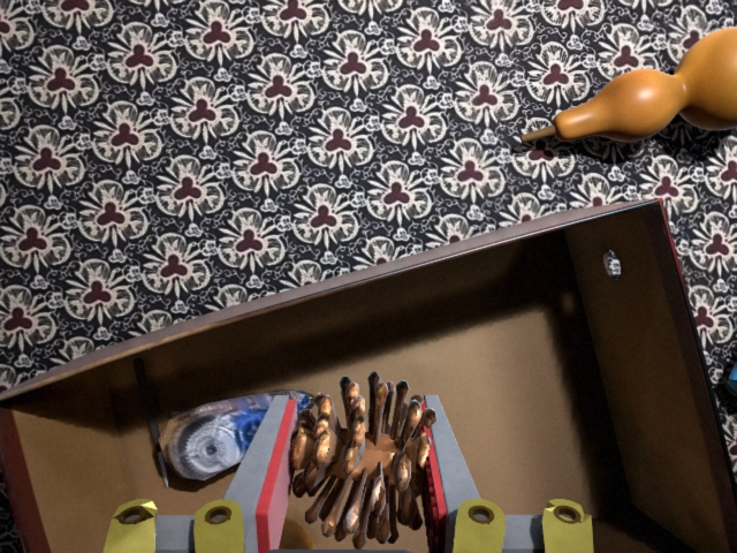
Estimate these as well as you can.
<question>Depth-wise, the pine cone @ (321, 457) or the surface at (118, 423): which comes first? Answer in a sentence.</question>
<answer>For the pine cone @ (321, 457) versus the surface at (118, 423), closer to the camera is the pine cone @ (321, 457).</answer>
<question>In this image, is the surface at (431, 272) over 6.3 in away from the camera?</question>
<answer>Yes.</answer>
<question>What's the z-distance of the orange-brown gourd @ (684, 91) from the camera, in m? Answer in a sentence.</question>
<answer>In camera coordinates, the orange-brown gourd @ (684, 91) has a depth of 0.314 m.</answer>
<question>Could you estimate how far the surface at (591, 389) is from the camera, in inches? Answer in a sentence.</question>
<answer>The surface at (591, 389) has a depth from the camera of 13.8 in.</answer>
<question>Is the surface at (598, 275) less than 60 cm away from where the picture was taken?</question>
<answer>Yes.</answer>
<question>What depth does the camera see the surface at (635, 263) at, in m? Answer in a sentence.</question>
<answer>The depth of the surface at (635, 263) is 0.277 m.</answer>
